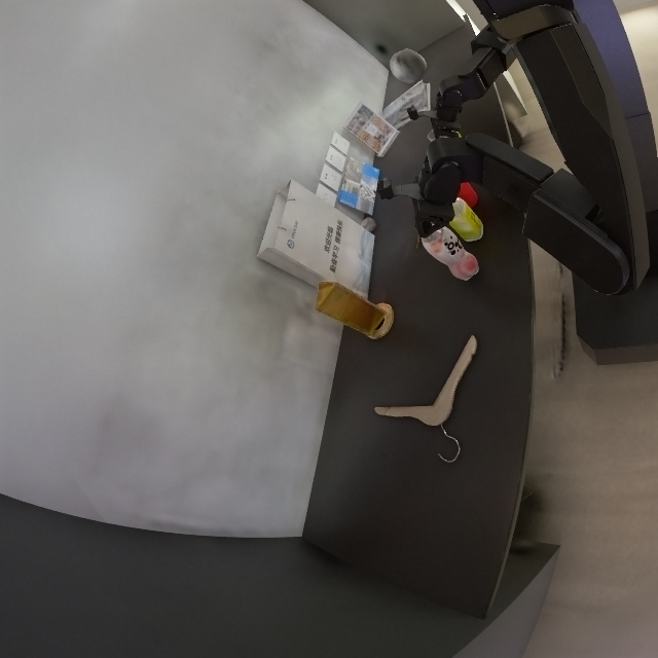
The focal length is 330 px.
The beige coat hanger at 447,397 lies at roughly 67.2 cm from the camera.
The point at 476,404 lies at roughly 62.1 cm from the camera.
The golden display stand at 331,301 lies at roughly 80.0 cm from the camera.
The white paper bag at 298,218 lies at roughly 86.9 cm from the camera.
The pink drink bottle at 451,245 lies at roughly 62.7 cm from the camera.
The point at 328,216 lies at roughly 96.0 cm from the camera.
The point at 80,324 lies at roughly 56.8 cm from the camera.
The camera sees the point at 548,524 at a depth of 89.4 cm.
